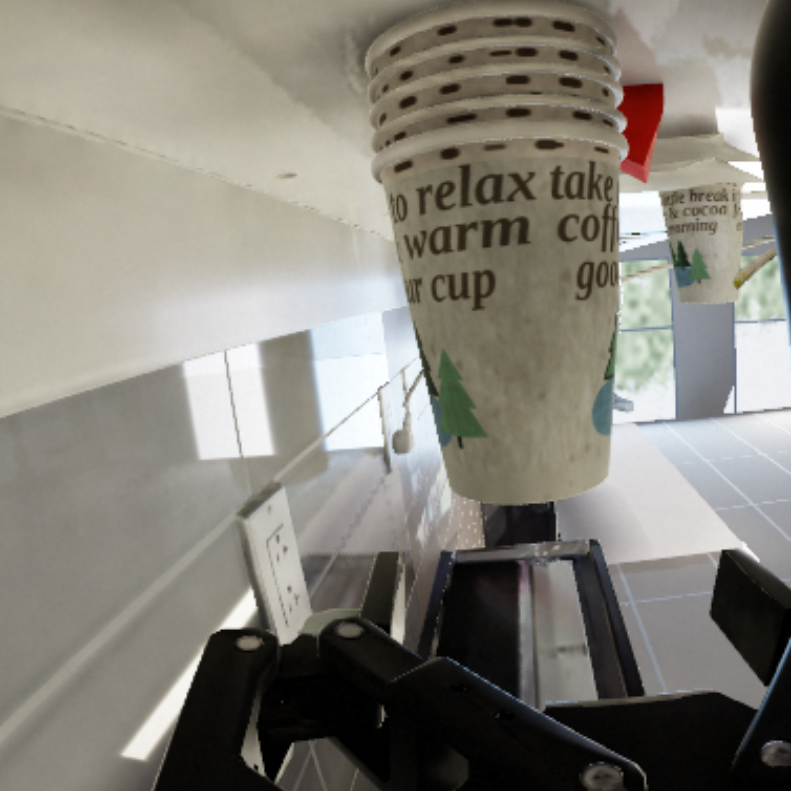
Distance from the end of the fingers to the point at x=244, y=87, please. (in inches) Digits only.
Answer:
7.8
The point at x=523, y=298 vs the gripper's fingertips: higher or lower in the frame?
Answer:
higher
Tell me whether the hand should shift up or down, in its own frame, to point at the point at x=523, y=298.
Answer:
up
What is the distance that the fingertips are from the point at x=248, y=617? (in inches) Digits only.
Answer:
10.4
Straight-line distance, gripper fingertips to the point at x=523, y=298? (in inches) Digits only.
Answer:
3.1
